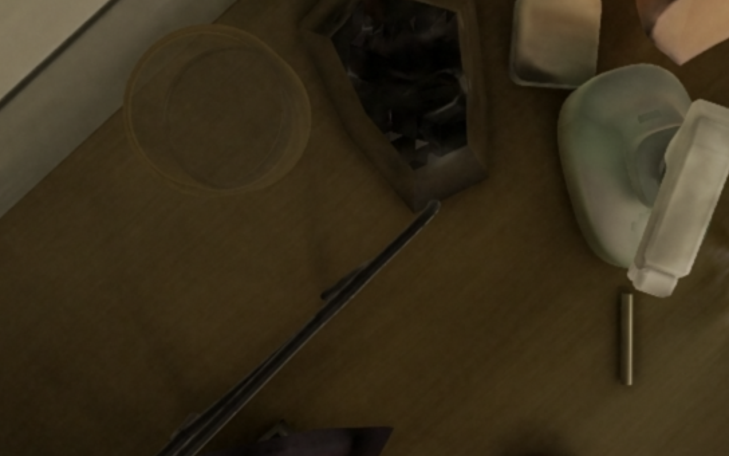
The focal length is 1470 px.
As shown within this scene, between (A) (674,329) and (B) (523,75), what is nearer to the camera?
(B) (523,75)

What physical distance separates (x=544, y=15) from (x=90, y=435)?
38.0 centimetres

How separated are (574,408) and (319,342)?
6.48 inches

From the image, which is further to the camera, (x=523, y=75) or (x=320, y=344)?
(x=320, y=344)

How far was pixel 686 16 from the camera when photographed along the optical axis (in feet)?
2.687

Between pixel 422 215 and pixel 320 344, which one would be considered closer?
pixel 422 215

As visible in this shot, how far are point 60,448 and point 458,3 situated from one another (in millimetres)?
368

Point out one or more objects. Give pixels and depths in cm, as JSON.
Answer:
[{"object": "off-white rounded block", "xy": [554, 26], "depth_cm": 85.8}, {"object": "clear container", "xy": [184, 103], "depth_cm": 91.7}]

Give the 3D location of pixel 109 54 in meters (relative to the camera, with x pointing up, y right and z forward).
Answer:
(0.089, -0.131, 0.765)

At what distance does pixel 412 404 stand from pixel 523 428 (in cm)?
7.1

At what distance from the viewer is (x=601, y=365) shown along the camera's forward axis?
0.919m

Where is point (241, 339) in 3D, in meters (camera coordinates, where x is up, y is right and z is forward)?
(-0.069, -0.076, 0.923)

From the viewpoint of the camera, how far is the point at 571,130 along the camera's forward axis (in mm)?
825

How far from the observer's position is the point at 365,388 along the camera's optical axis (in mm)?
923

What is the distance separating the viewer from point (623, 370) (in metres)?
0.911

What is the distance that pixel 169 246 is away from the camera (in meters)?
0.922

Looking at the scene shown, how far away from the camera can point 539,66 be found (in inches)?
33.84

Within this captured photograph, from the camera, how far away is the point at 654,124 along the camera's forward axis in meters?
0.746
